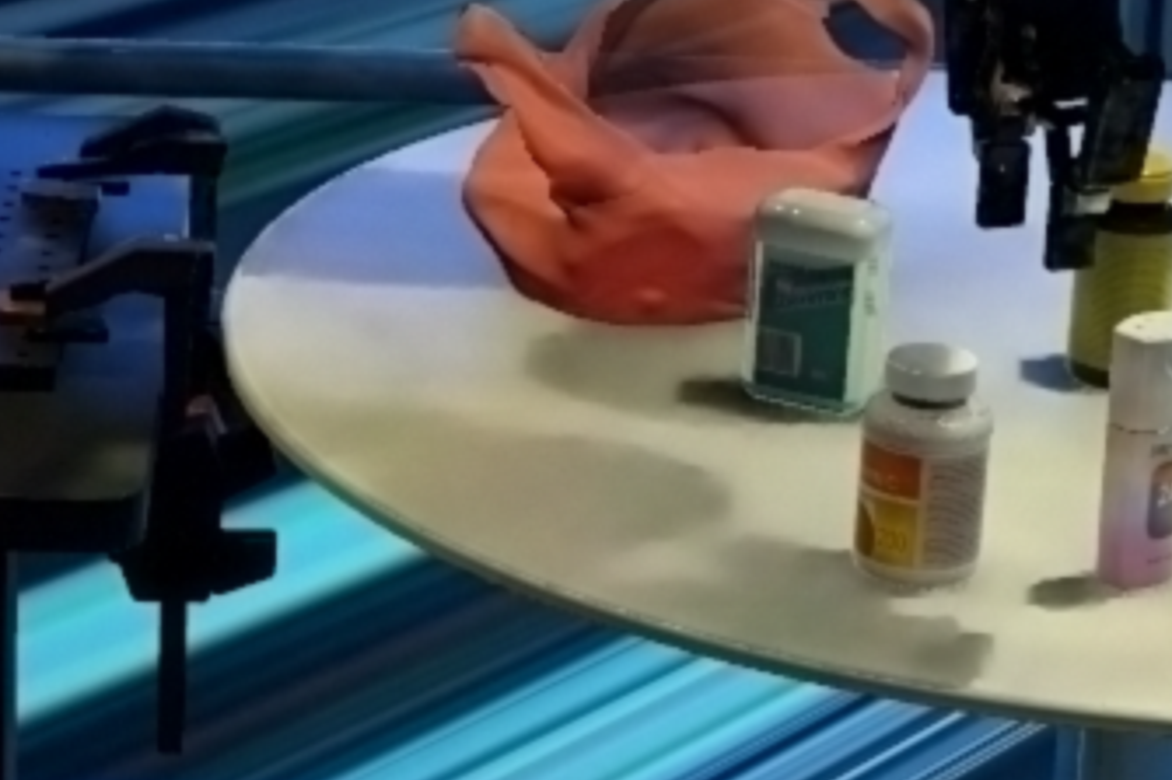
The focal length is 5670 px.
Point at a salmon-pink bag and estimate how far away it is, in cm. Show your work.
Location: (592, 155)
Edge pixels: (472, 162), (891, 134)
Size in pixels = √((891 - 472)² + (162 - 134)²) = 420 px
Actual size ≈ 20.6 cm
Distance from the camera = focal length × actual size / size in pixels = 5670 × 20.6 / 420 = 278.1 cm
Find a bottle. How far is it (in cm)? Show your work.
Location: (932, 456)
Edge pixels: (913, 586), (928, 403)
Size in pixels = √((928 - 913)² + (586 - 403)²) = 184 px
Actual size ≈ 8.0 cm
Distance from the camera = focal length × actual size / size in pixels = 5670 × 8.0 / 184 = 246.5 cm
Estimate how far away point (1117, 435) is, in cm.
241.8
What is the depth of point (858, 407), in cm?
261.5
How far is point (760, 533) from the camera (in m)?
2.47
